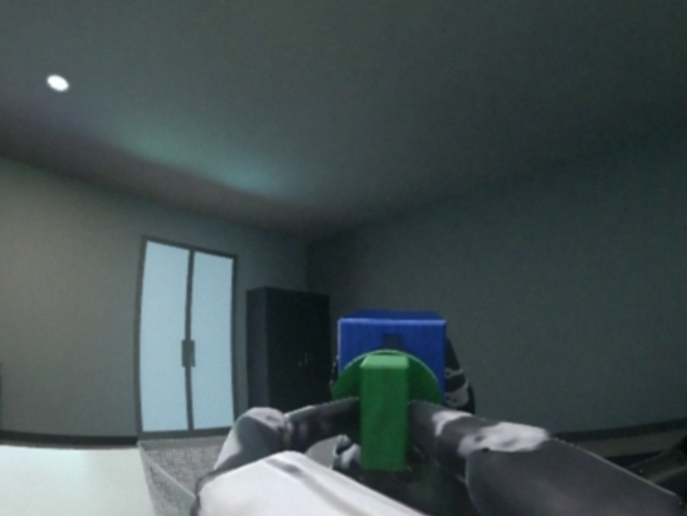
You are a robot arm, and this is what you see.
Question: What's the camera's distance to the spot at (134, 458)? Tell me briefly.
Answer: The depth is 72.1 cm.

Question: I need to know: is the spot at (534, 498) over 10 cm from the camera? Reply YES or NO.
Answer: NO.

Question: Looking at this photo, what's the depth of the spot at (429, 387)? Tell me briefly.
Answer: That's 13.5 cm.

Question: What's the z-distance of the spot at (459, 372) from the camera? Tell me briefly.
Answer: About 24.3 cm from the camera.

Question: I'm wondering how far the spot at (335, 423) is from the spot at (86, 495). Tell me briefly.
Answer: It's about 66.6 cm.

Question: the camera and the spot at (427, 510) more than 40 cm apart? Reply YES or NO.
Answer: NO.

Question: the depth at the spot at (86, 495)? Tell me briefly.
Answer: It's roughly 45.0 cm from the lens.

